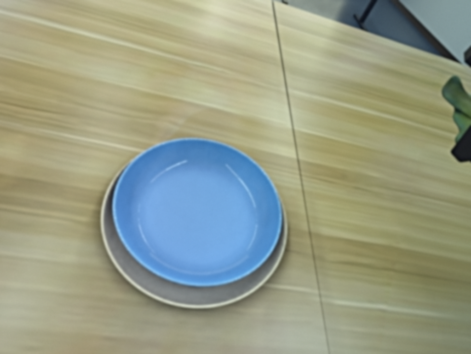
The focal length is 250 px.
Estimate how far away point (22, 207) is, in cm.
27.3
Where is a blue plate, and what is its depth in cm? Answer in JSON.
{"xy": [172, 187], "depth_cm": 32.7}
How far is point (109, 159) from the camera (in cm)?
33.8
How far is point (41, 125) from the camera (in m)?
0.341
